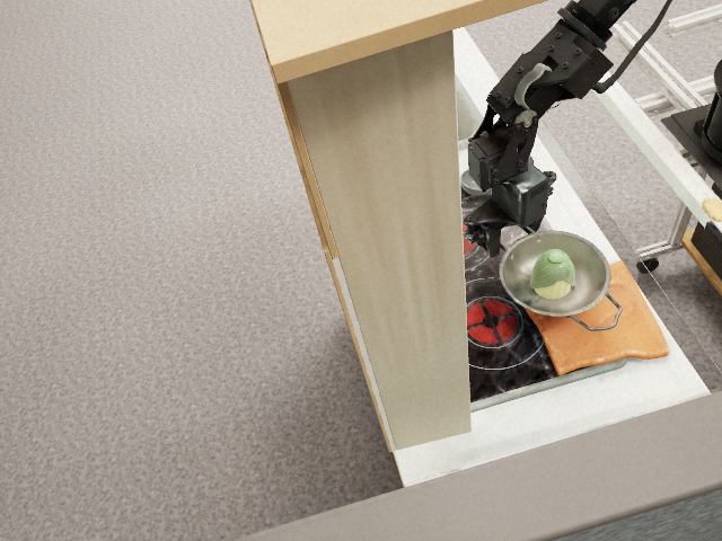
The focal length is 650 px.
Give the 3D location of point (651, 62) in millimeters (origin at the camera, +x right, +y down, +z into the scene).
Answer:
(370, -266, 843)

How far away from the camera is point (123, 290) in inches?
63.24

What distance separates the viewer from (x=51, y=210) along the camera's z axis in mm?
1829

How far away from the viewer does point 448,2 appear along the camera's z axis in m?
0.246

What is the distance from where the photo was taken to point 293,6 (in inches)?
10.32

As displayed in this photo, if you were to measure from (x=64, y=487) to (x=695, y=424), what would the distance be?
51.38 inches

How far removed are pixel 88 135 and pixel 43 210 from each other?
311mm

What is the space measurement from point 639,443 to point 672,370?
302 millimetres

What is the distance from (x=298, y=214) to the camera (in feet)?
5.466

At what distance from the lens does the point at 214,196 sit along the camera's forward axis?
1.755 meters

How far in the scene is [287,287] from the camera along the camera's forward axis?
153.1 centimetres

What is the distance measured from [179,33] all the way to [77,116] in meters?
0.486

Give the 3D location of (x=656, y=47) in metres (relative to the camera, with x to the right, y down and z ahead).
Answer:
(0.815, -0.616, 1.828)

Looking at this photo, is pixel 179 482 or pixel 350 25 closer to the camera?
pixel 350 25

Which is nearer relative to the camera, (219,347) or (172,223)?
(219,347)

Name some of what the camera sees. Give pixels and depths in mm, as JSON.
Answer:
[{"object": "silver metal pan", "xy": [589, 275], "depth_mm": 631}, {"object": "corn", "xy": [546, 271], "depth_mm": 602}]

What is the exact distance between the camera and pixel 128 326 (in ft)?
5.041

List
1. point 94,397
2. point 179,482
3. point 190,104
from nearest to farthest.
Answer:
point 179,482 < point 94,397 < point 190,104
